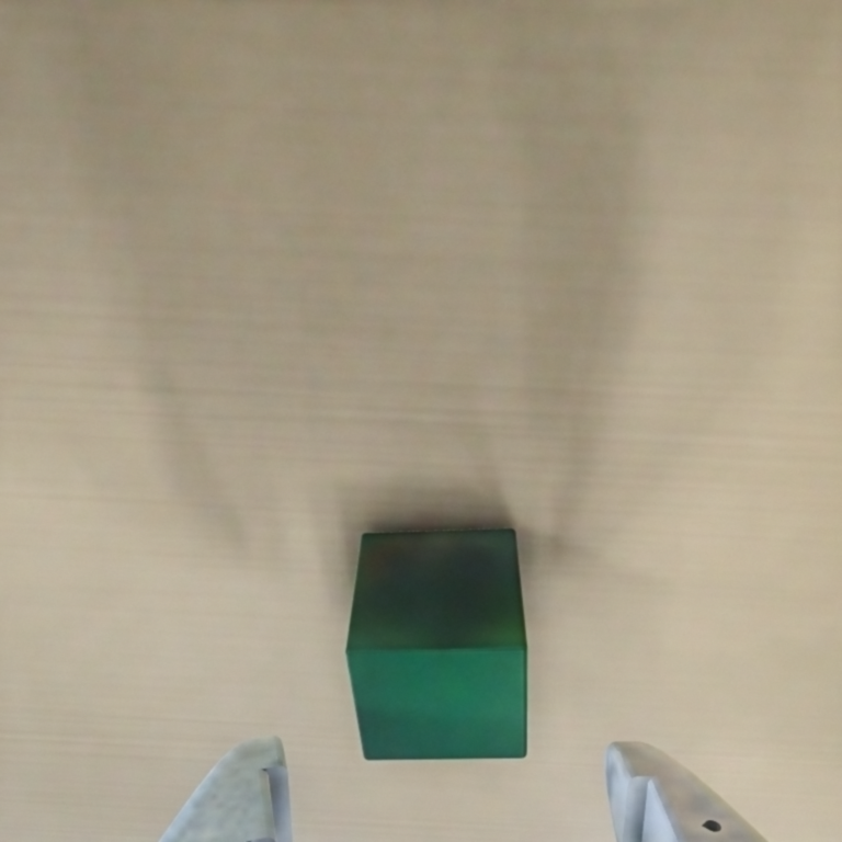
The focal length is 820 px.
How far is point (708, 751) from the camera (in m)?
0.133
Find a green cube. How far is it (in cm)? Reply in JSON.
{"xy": [461, 639], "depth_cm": 9.1}
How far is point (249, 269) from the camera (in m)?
0.089
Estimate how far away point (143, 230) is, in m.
0.087
